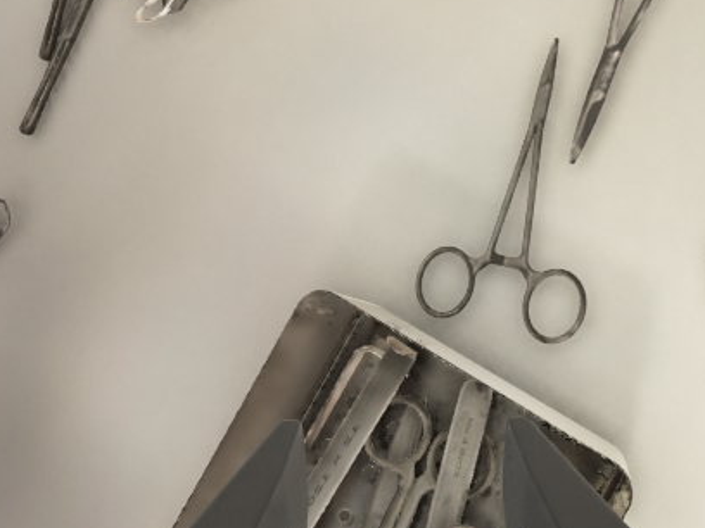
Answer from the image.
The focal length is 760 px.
How long would a straight line from the steel scissors at (386, 477) to the steel forceps at (533, 280) be? Roughly is fine. Don't use digits.
nine centimetres
I need the actual distance from the steel retractor at (341, 454) to the spot at pixel (686, 361), not the on-screen one. Roughly is fine. Don't use digits.
thirteen centimetres
Please report the distance between the lens and the spot at pixel (477, 323). Roughly is fine. Don't use digits.
thirty centimetres
Check whether the distance from the camera to the steel forceps at (533, 280) exceeds 50 centimetres. (Y/N)
N
Judge whether the steel scissors at (386, 477) lies more than 18 centimetres away from the camera. (Y/N)
Y
Using depth, how far is the spot at pixel (97, 437) from the spot at pixel (477, 323)? Roughly is fine. Don't use digits.
eighteen centimetres
Given the steel retractor at (341, 454) and the spot at pixel (225, 508), return the one farther from the camera.
the steel retractor at (341, 454)
